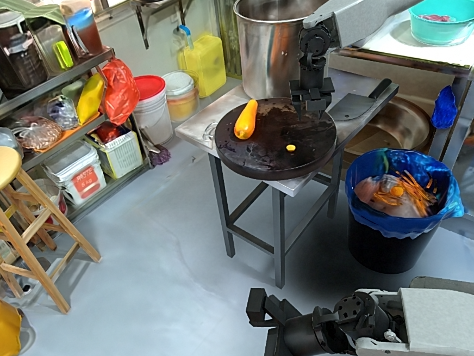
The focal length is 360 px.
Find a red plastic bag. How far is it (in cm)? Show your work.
Pixel: (119, 111)
Edge pixels: (118, 58), (125, 121)
Size in the image = sqrt((125 - 118)**2 + (121 - 58)**2) = 63 px
Actual size ~ 30.0 cm
Depth = focal length * actual size / size in the image = 360 * 30.0 / 63 = 171.4 cm
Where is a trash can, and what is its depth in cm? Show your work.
Pixel: (369, 225)
Edge pixels: (402, 148), (407, 270)
Size in the image = sqrt((407 - 402)**2 + (270 - 148)**2) = 122 px
Actual size ~ 48.9 cm
Depth = focal length * actual size / size in the image = 360 * 48.9 / 122 = 144.3 cm
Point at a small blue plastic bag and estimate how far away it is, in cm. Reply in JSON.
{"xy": [440, 118], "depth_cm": 129.2}
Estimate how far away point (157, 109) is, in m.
2.221
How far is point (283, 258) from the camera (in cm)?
139.0
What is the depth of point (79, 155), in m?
1.891
